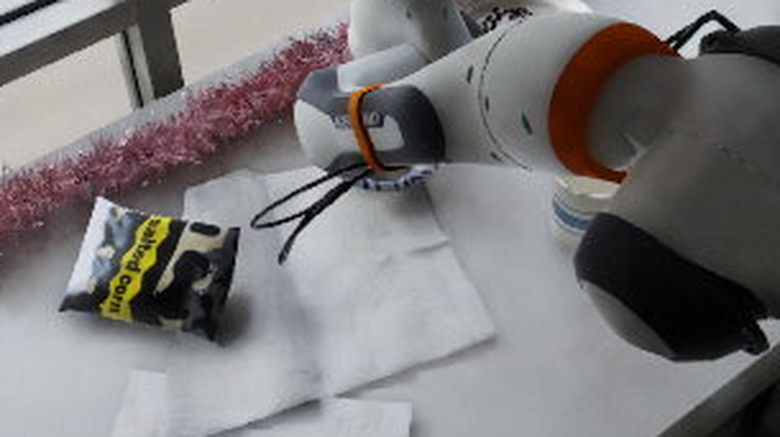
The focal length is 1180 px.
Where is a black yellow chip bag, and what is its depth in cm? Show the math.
Location: (134, 256)
Endpoints: (79, 253), (229, 287)
Span in the image = sqrt((229 - 79)^2 + (287 - 253)^2) = 154 px
Actual span: about 16.0 cm
Distance from the camera = focal length * actual span / span in the image = 1180 * 16.0 / 154 = 122.6 cm
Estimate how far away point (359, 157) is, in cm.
93.4
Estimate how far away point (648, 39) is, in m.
0.702
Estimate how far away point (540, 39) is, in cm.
73.2
